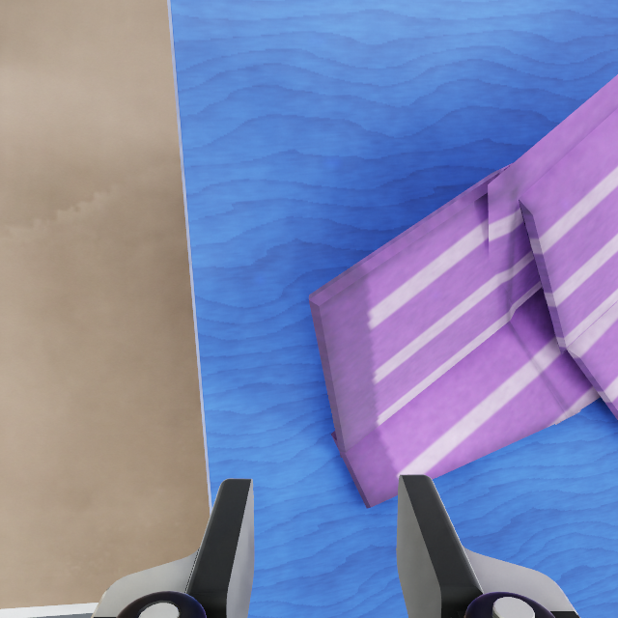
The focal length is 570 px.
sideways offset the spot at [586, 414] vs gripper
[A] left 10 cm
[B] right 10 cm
[B]
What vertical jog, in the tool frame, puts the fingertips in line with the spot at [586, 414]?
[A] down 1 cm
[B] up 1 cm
[A]
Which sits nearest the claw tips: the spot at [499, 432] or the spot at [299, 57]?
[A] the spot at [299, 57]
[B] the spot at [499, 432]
[B]
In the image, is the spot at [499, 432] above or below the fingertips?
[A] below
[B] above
[B]
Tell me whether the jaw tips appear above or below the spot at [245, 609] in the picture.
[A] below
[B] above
[B]
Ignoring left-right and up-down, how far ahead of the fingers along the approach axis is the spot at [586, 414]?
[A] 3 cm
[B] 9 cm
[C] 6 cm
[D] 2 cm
[B]
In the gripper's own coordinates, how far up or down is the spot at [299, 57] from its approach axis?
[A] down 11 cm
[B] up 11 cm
[B]
